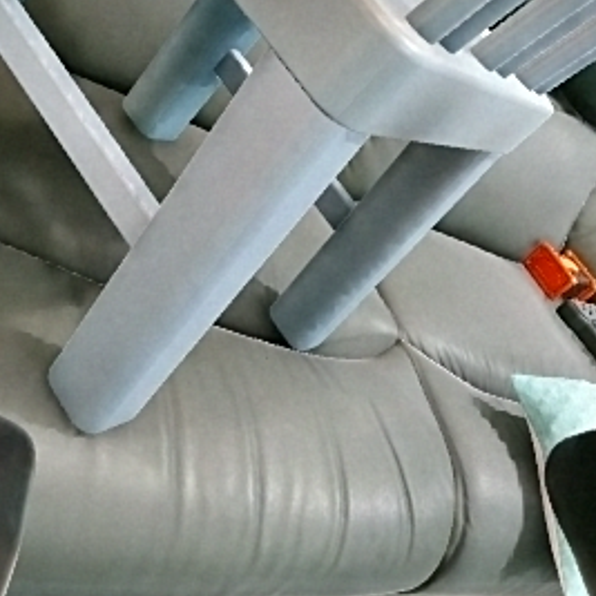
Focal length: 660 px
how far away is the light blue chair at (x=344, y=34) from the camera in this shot Approximately 29.3 centimeters.
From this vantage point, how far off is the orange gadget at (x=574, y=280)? I'd estimate 115.4 centimeters.
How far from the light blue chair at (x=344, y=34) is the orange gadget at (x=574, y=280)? approx 96.9 centimeters
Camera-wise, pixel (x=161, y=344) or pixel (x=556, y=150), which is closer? Should be pixel (x=161, y=344).
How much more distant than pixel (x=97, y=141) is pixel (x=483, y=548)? Estimated 28.1 centimeters.
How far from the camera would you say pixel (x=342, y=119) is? 30.7 centimeters, roughly.
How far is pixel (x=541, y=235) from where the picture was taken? Its depth is about 120.9 centimeters.
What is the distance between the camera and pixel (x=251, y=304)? It's roughly 64.6 centimeters from the lens.
